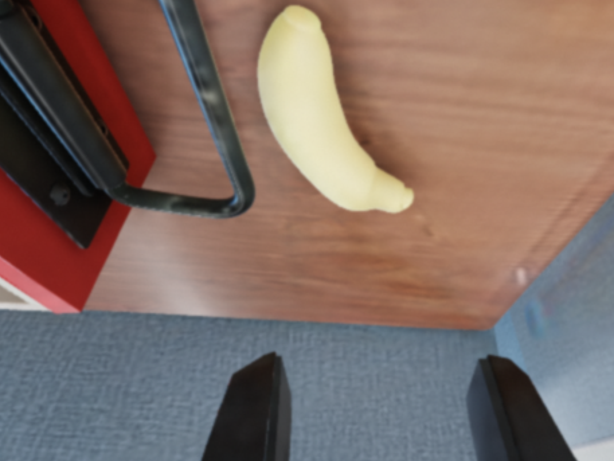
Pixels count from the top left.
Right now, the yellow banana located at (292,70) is 9.8 centimeters from the gripper tips.
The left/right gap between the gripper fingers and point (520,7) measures 4.8 centimeters right.
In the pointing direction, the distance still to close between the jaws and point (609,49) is 9.5 centimeters.
